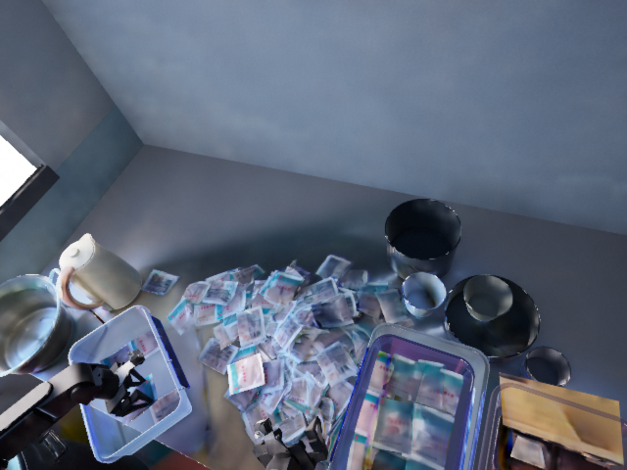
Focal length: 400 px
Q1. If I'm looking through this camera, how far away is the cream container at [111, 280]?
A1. 122.8cm.

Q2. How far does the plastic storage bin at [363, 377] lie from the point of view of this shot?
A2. 93.5cm.

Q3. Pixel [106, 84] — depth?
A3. 152.4cm.

